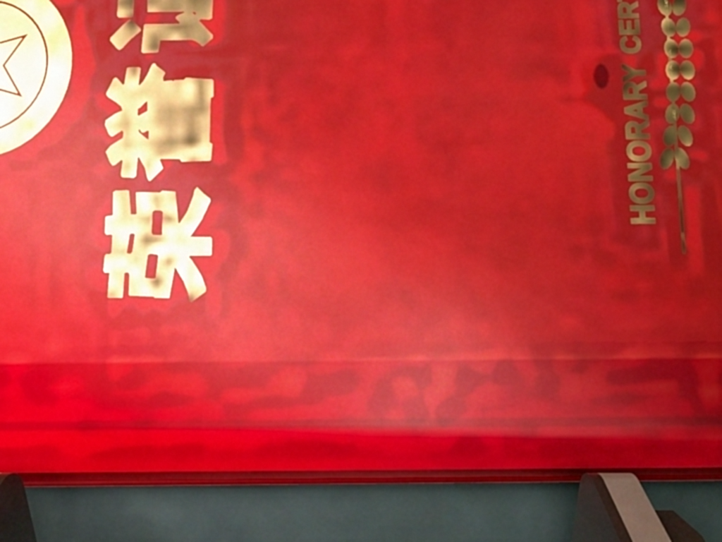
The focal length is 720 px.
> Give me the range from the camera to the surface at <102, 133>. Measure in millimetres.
135
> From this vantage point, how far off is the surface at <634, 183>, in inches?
5.2
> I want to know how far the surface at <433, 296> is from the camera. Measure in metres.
0.130
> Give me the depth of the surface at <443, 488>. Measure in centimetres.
13.3
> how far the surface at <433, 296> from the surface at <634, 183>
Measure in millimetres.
43
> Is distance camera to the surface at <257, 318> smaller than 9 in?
Yes.
